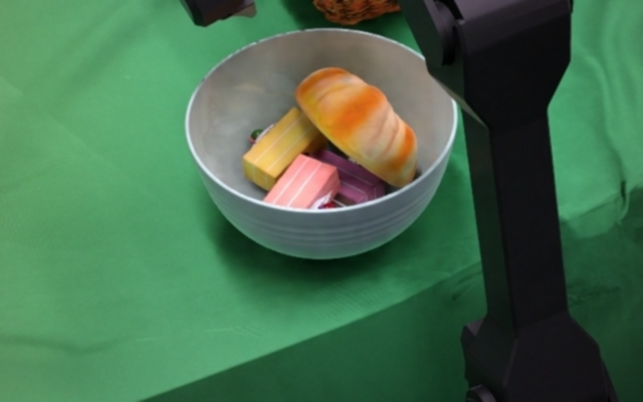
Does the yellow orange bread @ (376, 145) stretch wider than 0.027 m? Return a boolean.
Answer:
True
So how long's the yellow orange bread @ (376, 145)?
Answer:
0.11 m
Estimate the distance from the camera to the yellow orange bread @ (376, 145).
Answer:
1.43 m
